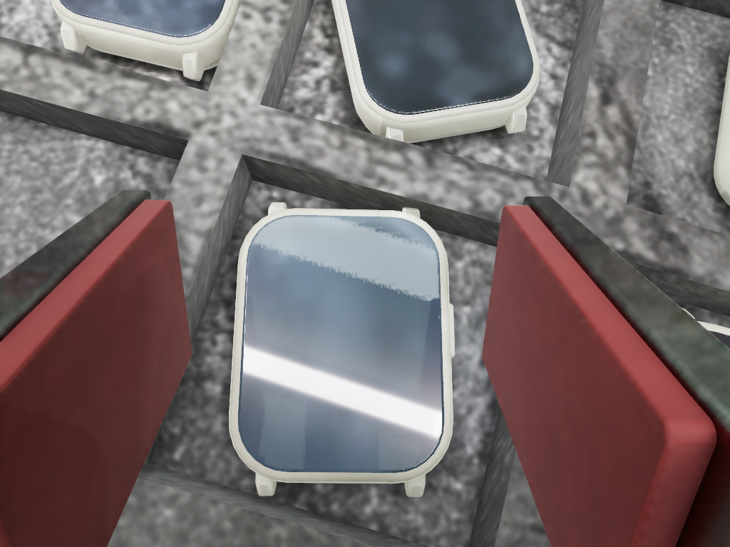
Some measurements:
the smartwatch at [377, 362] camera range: 0.095 metres
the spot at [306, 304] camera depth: 0.097 metres
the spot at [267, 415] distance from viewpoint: 0.092 metres
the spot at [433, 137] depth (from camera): 0.114 metres
